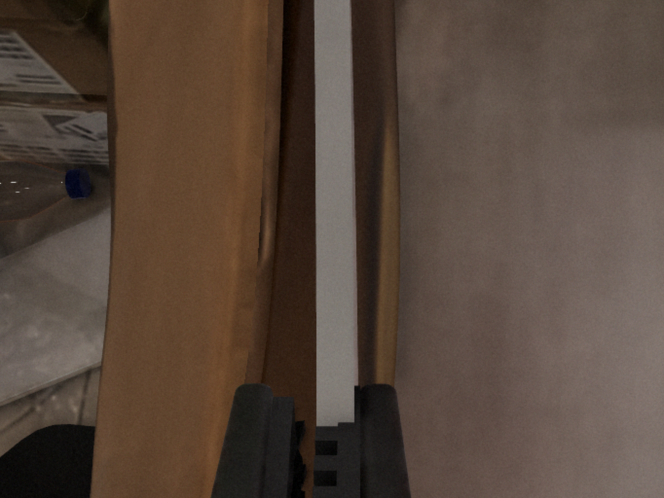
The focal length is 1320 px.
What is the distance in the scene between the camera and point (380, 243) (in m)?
0.386

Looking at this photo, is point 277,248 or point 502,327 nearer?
point 277,248

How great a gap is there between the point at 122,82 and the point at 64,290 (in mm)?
1013

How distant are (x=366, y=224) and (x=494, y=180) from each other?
0.076m

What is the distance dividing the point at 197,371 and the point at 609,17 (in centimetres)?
22.4

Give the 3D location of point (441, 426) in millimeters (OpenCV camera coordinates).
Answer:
(34, 55, 409)

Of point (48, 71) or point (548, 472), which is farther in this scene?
point (48, 71)

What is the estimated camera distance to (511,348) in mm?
411

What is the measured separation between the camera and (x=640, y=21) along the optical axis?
16.97 inches

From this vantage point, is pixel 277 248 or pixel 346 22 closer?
pixel 346 22

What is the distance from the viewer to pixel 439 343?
1.365 feet

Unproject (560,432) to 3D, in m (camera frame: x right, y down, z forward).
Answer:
(0.070, 0.056, 0.400)

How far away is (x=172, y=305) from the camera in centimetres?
30.2

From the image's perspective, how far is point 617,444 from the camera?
39.6 centimetres

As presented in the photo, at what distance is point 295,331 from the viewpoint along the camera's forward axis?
294 millimetres

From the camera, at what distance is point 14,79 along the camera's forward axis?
1.214 m

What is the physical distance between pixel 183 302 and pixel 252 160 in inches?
1.64
